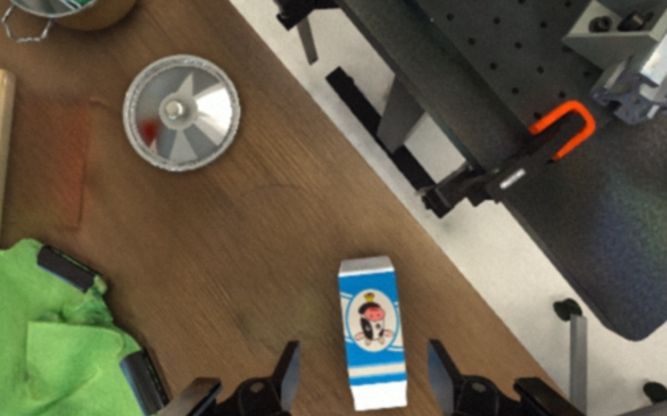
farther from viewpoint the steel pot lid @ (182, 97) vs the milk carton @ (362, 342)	The steel pot lid.
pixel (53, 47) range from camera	24.7 centimetres.
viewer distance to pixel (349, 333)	19.4 centimetres.
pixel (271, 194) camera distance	23.5 centimetres.
